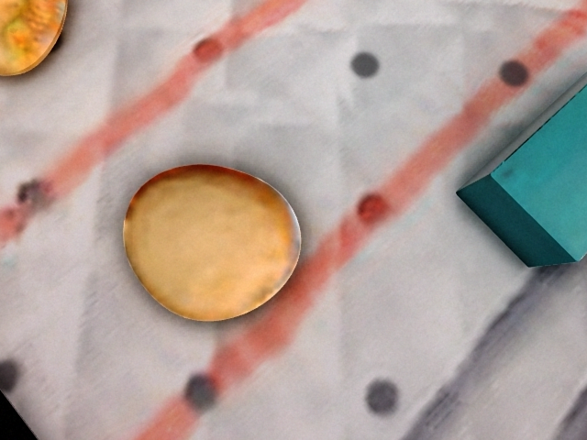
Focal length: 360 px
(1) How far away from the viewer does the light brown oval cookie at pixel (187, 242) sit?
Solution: 85 mm.
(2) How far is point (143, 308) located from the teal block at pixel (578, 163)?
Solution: 113 mm.
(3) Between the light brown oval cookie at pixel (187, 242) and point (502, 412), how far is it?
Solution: 88 mm.
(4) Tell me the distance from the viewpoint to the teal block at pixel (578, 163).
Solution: 91 mm.
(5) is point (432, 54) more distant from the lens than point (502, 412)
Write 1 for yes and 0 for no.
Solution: 1
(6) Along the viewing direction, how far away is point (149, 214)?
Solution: 85 mm.
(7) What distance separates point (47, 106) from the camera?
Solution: 98 mm.
